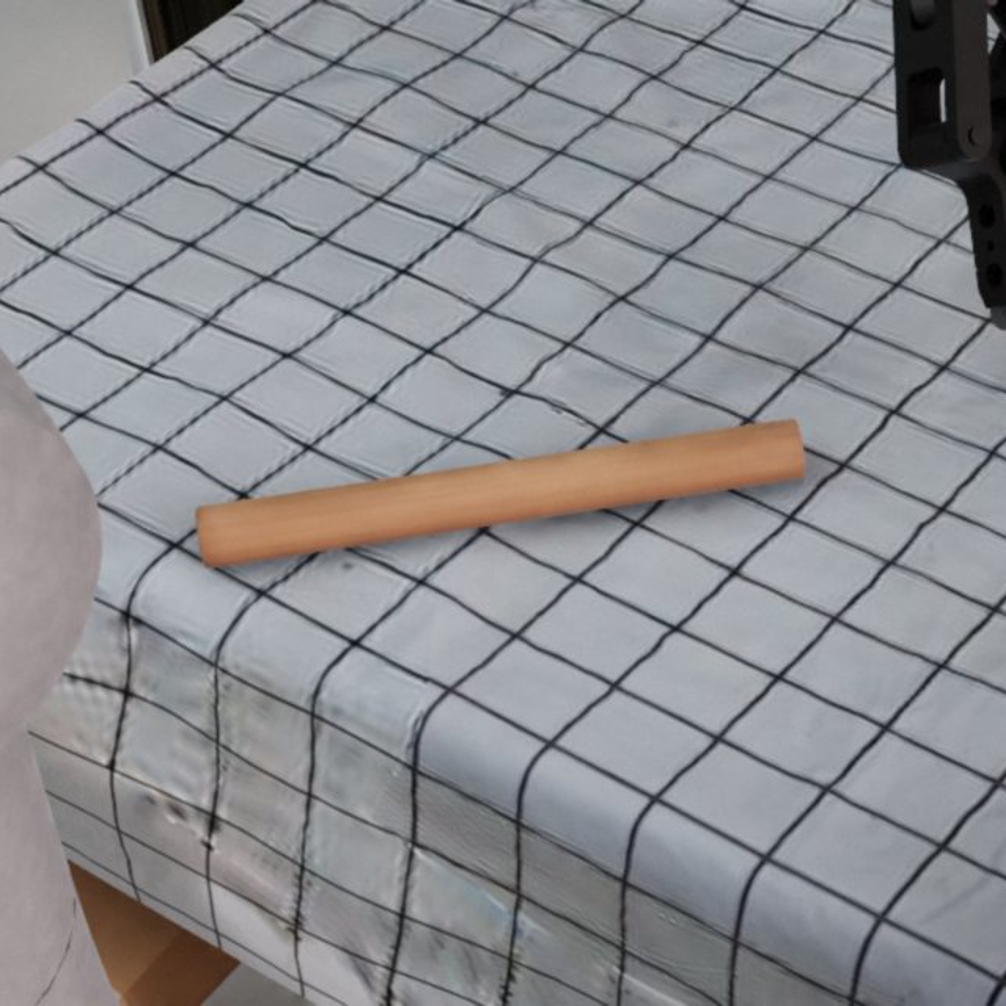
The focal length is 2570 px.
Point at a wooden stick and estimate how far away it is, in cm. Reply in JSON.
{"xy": [521, 500], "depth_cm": 100.8}
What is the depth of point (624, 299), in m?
1.131
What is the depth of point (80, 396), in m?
1.093
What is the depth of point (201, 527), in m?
0.992
